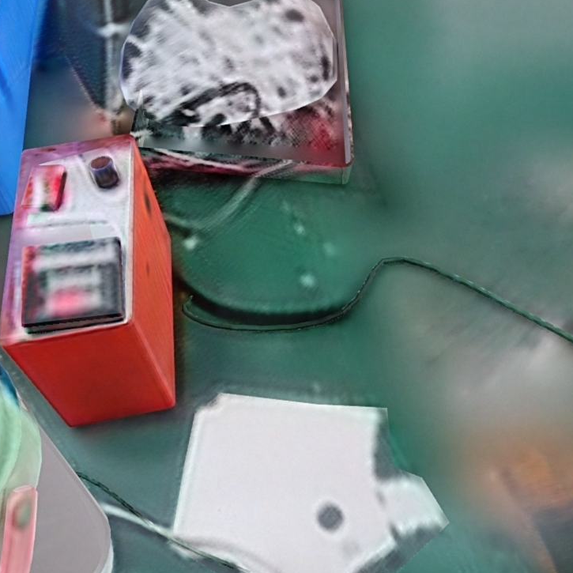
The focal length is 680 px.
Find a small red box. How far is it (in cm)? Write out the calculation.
Location: (99, 217)
Edge pixels: (80, 141), (88, 424)
Span in the image = √((88 - 80)² + (424 - 141)²) = 283 px
Actual span ≈ 17.3 cm
Distance from the camera = focal length × actual span / span in the image = 680 × 17.3 / 283 = 41.6 cm
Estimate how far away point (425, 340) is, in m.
0.454
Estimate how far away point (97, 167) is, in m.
0.389
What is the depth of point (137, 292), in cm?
37.2
